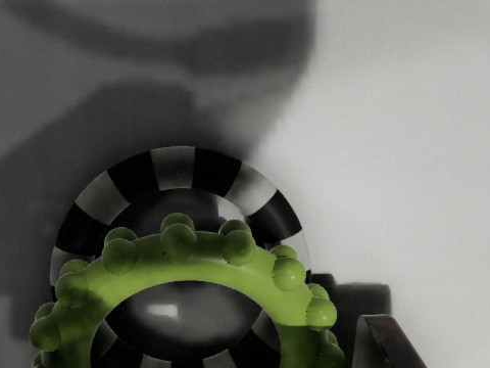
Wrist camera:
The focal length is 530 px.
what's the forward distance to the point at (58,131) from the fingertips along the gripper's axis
Approximately 1.7 cm.

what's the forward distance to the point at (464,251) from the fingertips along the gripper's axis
Approximately 1.2 cm.

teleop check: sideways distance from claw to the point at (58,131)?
Left by 2.7 cm.

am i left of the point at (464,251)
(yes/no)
Yes.

